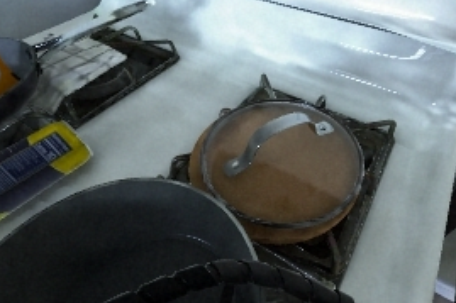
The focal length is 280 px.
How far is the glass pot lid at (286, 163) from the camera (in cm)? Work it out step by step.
Actual size ≈ 16.3 cm
Opposite edges: (200, 163), (364, 163)
Size in the image = 364 − 200 = 164 px
Depth = focal length × actual size / size in the image = 280 × 16.3 / 164 = 27.8 cm
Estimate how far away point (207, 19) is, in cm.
51.4
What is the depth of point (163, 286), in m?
0.115
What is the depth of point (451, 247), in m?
0.883
